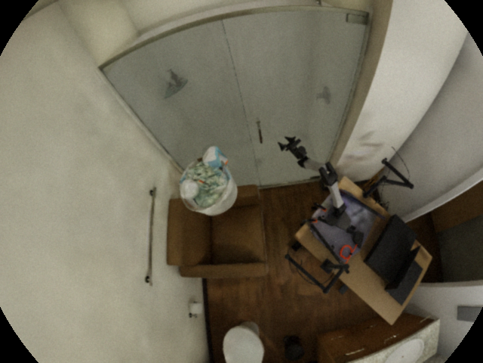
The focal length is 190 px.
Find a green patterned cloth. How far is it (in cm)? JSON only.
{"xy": [213, 184], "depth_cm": 130.9}
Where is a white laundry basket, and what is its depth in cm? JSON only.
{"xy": [223, 206], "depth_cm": 141.2}
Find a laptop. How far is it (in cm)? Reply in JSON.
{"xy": [403, 290], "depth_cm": 90.4}
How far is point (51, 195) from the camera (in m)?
0.477
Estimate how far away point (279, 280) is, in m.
1.859
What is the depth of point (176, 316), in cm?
119.4
